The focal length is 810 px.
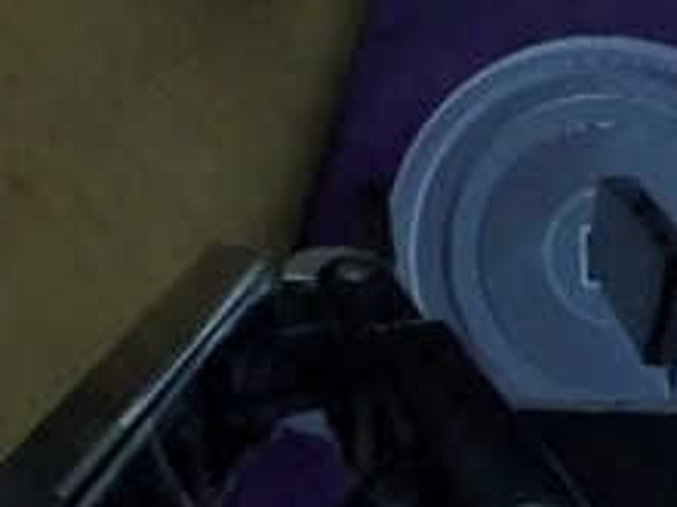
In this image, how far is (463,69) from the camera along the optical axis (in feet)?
0.606

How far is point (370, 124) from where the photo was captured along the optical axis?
0.182 m

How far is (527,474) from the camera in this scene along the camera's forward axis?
0.083 metres

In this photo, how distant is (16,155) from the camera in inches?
7.43

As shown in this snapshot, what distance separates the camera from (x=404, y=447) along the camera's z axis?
3.69 inches

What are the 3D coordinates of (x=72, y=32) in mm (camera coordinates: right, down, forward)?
(-65, -54, 191)

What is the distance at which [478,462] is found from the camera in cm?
8.4

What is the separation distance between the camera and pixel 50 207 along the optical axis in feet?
0.616

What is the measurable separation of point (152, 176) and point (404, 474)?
0.391 feet

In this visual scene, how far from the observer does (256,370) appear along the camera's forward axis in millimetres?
124

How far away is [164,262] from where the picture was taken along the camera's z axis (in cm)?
18.7

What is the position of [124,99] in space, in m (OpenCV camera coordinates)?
(-0.051, -0.037, 0.190)

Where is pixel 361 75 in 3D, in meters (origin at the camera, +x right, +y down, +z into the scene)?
(0.005, -0.041, 0.183)

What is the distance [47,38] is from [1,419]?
0.296 feet
